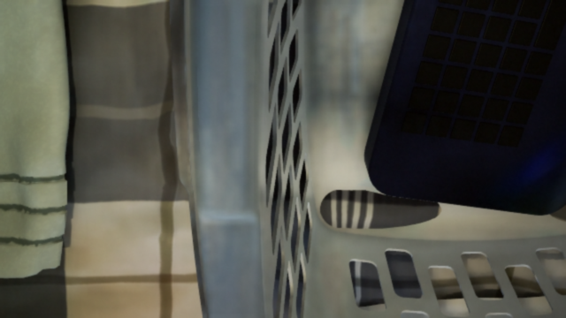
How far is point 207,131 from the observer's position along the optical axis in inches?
7.54

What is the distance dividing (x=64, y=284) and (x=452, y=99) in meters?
0.34

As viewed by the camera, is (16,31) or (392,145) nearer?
(16,31)

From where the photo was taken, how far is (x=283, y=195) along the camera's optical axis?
329 mm

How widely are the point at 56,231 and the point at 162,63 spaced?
5.56 inches

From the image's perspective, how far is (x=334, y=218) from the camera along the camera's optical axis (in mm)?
503

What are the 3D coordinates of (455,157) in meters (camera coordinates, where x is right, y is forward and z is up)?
(0.130, 0.470, 0.001)

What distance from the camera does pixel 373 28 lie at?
44.4 cm

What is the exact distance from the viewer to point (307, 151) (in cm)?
46.3

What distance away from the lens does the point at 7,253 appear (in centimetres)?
44.5

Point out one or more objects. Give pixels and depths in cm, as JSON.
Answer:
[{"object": "white laundry basket", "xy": [214, 132], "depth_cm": 19.1}]

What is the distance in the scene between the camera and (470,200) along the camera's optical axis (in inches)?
19.24

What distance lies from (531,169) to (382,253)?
0.431ft

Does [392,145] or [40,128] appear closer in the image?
[40,128]

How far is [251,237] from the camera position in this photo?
21.5 centimetres

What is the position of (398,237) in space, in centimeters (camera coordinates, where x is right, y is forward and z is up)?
(9.4, 51.3, -6.4)

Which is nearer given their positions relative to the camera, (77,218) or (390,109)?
(390,109)
